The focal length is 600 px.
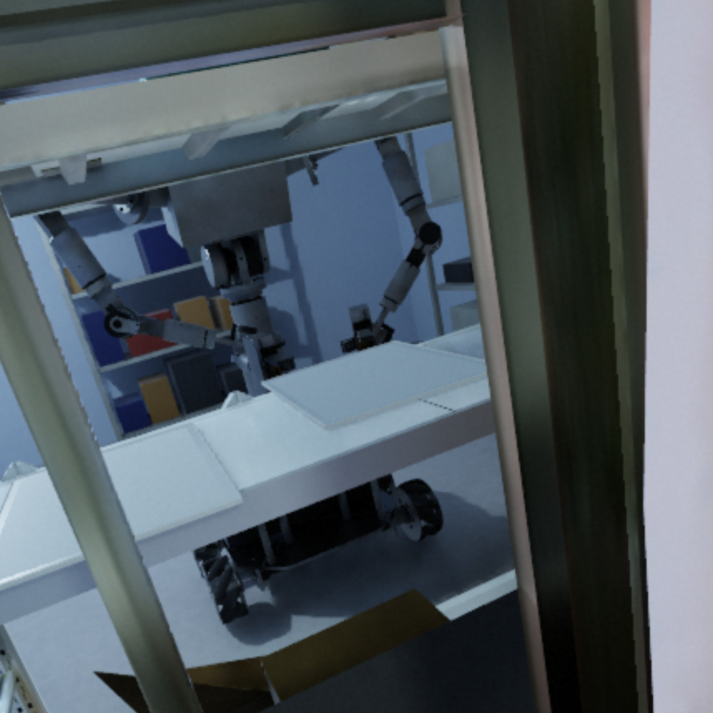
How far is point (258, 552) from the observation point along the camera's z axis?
5.406ft

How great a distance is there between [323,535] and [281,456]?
38.59 inches

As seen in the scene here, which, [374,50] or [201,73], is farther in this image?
[374,50]

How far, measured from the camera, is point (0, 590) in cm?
57.5

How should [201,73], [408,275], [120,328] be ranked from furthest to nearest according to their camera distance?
1. [408,275]
2. [120,328]
3. [201,73]

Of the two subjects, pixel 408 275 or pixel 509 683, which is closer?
pixel 509 683

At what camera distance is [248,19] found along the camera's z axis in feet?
1.445

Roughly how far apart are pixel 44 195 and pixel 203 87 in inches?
16.77

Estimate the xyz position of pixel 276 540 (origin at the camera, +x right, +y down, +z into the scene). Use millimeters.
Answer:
(-236, 547, 1695)

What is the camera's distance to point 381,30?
463 millimetres

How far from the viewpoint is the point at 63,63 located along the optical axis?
0.395 metres

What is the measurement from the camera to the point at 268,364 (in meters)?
1.300

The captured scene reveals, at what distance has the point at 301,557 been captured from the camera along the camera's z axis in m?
1.573

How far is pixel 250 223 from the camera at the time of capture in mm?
1549

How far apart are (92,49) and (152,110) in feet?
0.694

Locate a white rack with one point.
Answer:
(201, 133)

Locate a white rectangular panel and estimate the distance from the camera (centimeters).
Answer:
(339, 381), 106.6 centimeters

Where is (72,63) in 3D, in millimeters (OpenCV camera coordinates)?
(-177, -176, 397)

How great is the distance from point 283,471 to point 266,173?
99.5 cm
